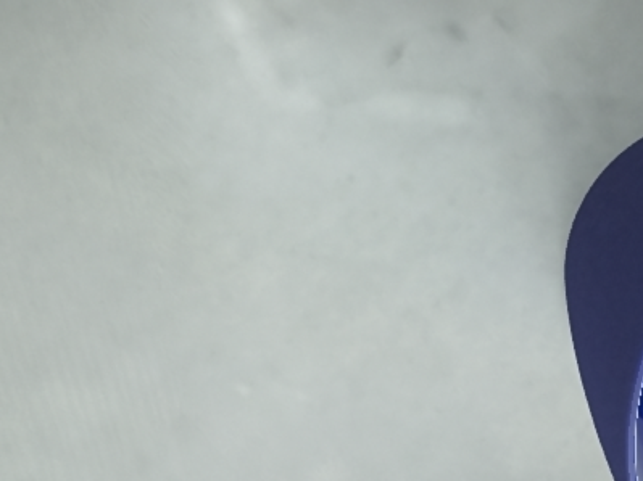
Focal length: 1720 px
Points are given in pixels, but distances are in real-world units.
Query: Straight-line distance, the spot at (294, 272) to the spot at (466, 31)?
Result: Approximately 4.8 cm.
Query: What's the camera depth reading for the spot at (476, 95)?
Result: Somewhere near 28.0 cm.
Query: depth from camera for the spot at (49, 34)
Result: About 26.8 cm.
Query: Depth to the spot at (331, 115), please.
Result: It's 27.8 cm away.
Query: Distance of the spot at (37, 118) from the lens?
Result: About 27.1 cm.
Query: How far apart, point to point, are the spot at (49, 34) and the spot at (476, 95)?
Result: Roughly 6.9 cm in a straight line.
